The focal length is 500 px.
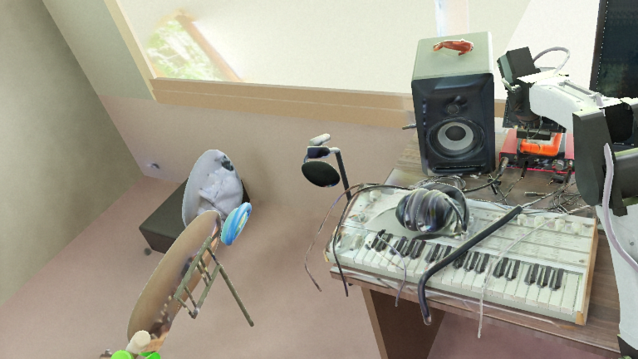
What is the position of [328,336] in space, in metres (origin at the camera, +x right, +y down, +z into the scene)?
(0.036, 0.593, 1.877)

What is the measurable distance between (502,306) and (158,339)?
44.30 inches

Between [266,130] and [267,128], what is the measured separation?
0.043 feet

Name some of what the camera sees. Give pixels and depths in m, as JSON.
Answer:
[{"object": "black speaker", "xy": [439, 105], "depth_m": 1.104}, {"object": "black headphones", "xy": [417, 213], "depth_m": 1.012}]

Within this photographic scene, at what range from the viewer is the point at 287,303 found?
6.700 ft

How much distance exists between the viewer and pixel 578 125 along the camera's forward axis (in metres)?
0.643

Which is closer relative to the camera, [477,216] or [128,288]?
[477,216]

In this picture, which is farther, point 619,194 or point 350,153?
point 350,153

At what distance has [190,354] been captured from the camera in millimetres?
1960

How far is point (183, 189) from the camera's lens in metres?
2.554

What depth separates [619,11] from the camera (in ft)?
3.100

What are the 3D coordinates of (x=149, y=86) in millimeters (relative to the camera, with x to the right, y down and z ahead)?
(-827, -453, 2426)

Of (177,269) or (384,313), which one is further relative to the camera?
(177,269)

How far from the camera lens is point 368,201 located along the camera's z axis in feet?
3.835

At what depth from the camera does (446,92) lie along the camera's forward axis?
1.083 m

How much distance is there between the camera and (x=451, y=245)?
1.016 meters

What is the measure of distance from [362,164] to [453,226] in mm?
1021

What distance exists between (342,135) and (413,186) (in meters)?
0.792
